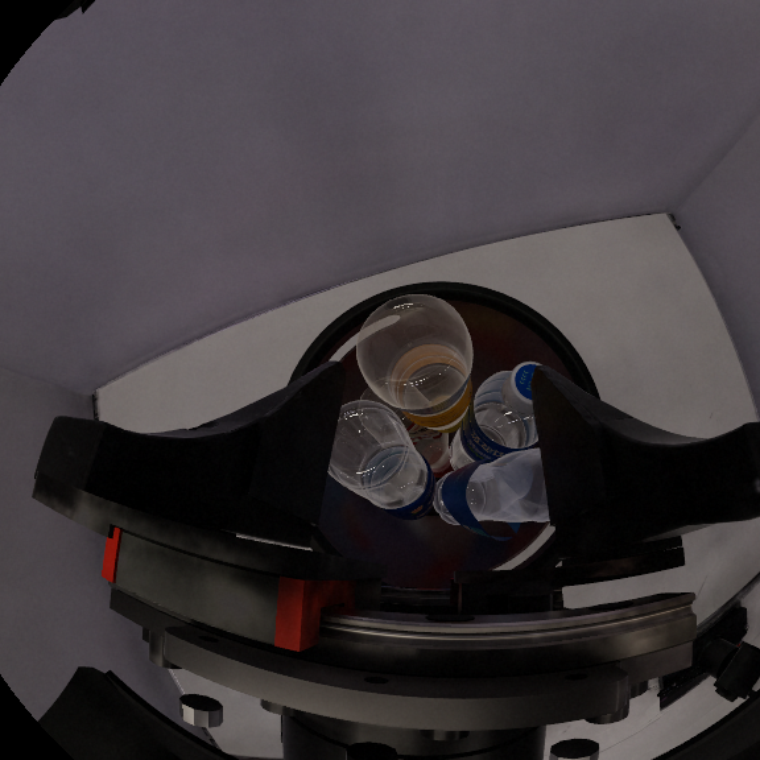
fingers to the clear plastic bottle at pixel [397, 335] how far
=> 6.5 cm
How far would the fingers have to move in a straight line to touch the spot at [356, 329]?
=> 10.2 cm
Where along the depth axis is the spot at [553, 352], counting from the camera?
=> 22.4 cm
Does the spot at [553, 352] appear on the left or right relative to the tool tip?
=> Right
